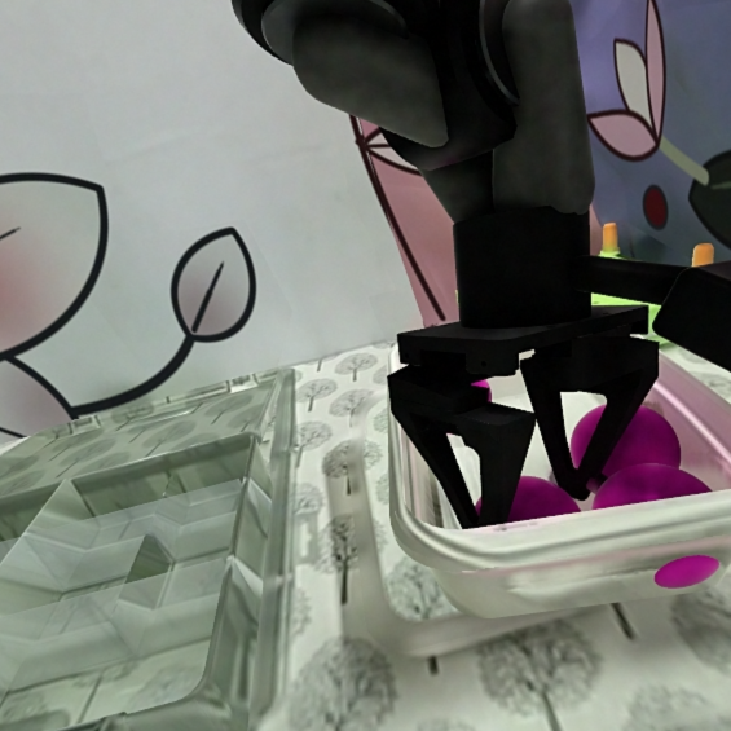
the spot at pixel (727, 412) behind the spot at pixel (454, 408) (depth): 30 mm.
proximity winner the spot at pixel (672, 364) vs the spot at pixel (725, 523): The spot at pixel (725, 523).
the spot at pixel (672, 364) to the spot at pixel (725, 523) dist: 109 mm.
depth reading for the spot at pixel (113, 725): 170 mm.
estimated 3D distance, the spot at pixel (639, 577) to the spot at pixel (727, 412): 85 mm.
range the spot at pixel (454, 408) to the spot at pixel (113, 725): 173 mm.
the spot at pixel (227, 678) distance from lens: 195 mm.
